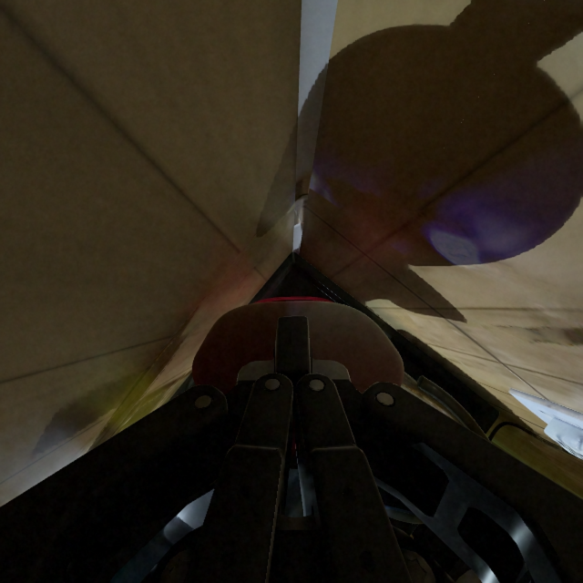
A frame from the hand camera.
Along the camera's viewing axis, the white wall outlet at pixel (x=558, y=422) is 11 in out.
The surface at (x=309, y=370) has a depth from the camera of 3 in.
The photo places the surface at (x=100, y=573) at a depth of 2 in.
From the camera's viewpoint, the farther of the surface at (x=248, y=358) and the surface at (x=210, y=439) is the surface at (x=248, y=358).
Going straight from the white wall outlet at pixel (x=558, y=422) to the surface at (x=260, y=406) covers 15 in.
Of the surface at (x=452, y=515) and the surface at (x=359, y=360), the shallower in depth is the surface at (x=452, y=515).
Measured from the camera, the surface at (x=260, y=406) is 3 in away.
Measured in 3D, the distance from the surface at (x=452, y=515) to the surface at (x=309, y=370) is 2 in.
